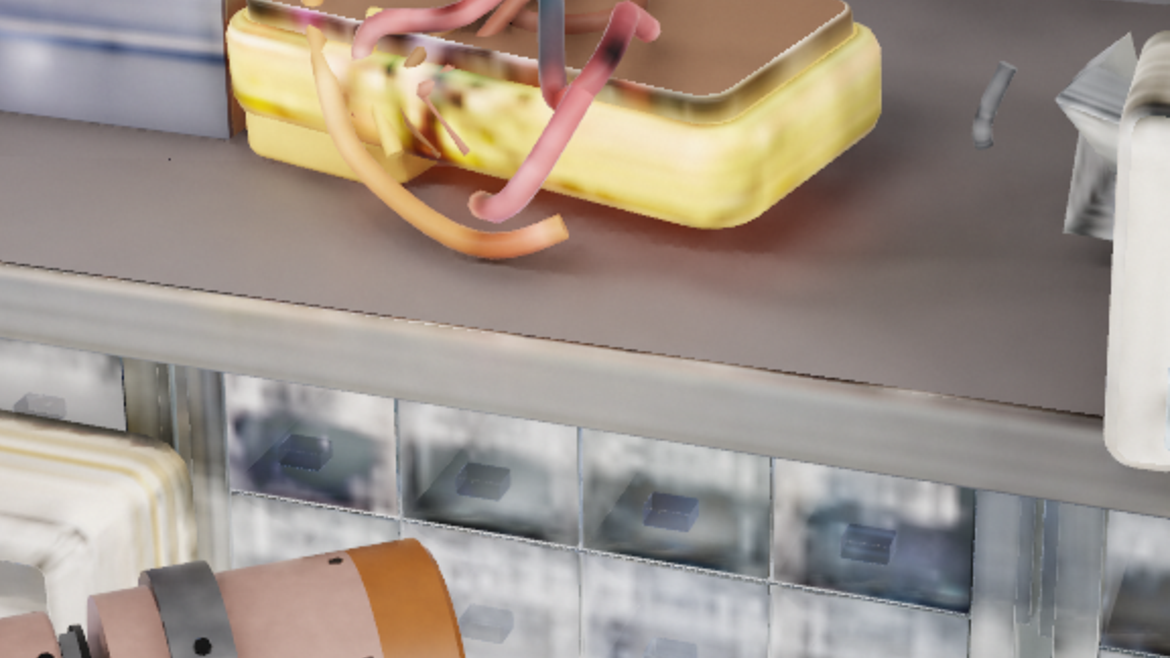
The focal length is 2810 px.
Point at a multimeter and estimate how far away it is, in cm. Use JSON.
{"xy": [740, 130], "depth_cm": 72.1}
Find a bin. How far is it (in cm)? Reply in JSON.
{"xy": [13, 31], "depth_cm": 86.5}
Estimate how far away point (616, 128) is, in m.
0.73
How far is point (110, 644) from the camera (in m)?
0.55
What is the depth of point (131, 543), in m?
0.87
